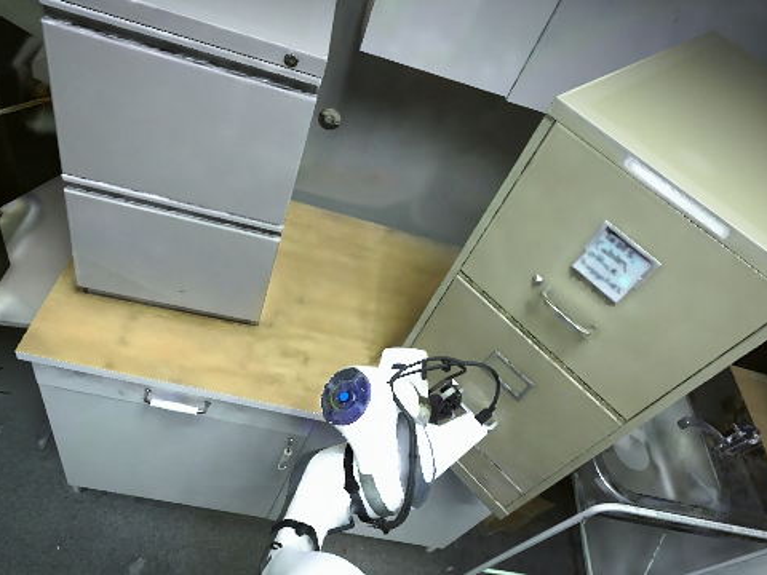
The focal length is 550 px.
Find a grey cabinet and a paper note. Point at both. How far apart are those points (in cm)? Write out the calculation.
Grey cabinet: pixel (208, 467), depth ≈ 148.9 cm
Paper note: pixel (608, 259), depth ≈ 74.7 cm
Difference across the image ≈ 92.4 cm
Depth difference = 148.9 − 74.7 = 74.2 cm
Straight-line distance = √(difference across the image² + depth difference²) = √(92.4² + 74.2²) = 118.5 cm
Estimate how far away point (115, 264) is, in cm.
109.4
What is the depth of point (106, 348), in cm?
112.9
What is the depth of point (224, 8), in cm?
77.0
